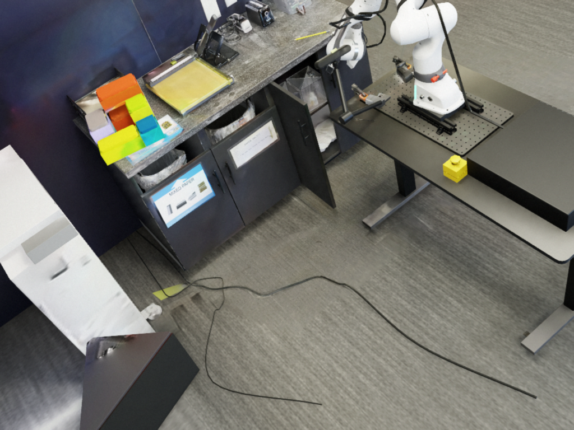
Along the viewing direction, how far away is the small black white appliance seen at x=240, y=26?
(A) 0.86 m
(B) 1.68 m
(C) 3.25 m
C
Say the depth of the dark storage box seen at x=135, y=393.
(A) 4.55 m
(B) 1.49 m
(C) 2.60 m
C
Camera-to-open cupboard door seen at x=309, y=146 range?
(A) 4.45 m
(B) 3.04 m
B
